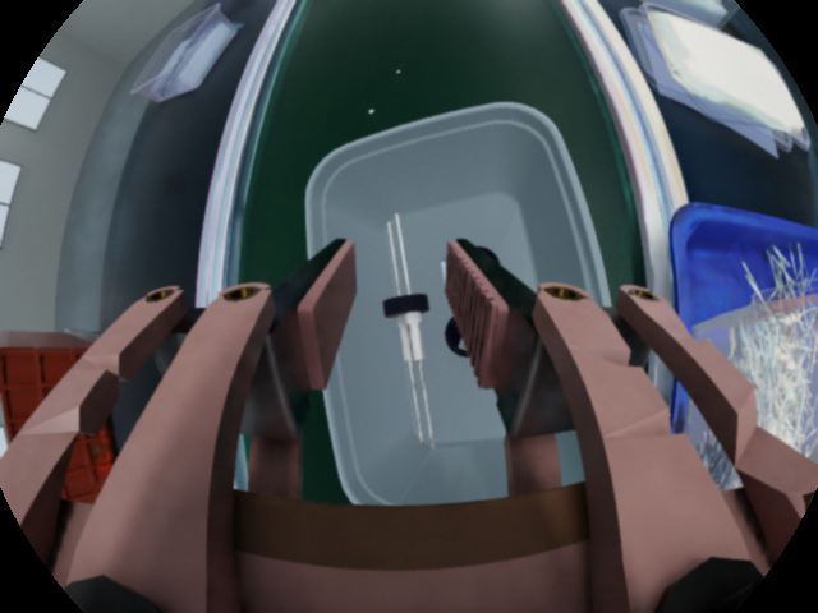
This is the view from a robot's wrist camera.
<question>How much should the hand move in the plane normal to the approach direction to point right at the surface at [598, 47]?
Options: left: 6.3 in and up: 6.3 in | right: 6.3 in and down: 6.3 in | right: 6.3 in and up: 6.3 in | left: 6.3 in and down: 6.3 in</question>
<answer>right: 6.3 in and up: 6.3 in</answer>
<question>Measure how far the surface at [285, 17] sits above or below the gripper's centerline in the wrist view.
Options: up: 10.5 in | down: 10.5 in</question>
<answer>up: 10.5 in</answer>
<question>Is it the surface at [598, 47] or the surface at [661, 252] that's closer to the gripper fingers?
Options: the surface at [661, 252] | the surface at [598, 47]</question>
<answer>the surface at [661, 252]</answer>
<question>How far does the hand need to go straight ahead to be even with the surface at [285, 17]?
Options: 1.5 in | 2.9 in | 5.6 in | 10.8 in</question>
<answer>10.8 in</answer>
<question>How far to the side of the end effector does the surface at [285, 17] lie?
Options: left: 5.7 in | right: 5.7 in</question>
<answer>left: 5.7 in</answer>
